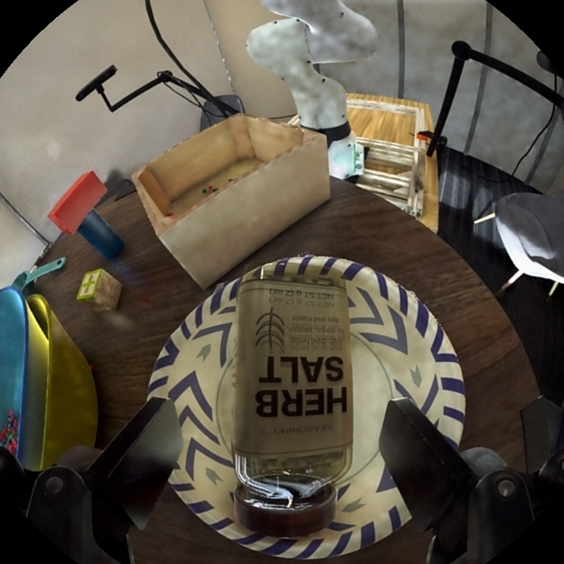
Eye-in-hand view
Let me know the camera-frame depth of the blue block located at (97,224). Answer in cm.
18.8 centimetres
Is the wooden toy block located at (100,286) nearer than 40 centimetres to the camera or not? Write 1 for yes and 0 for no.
1
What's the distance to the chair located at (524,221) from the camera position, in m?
0.880 metres
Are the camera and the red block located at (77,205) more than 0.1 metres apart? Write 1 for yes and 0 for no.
1
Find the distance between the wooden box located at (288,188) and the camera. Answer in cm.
16.2 centimetres
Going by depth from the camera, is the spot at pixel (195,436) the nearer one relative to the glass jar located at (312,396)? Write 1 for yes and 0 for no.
0
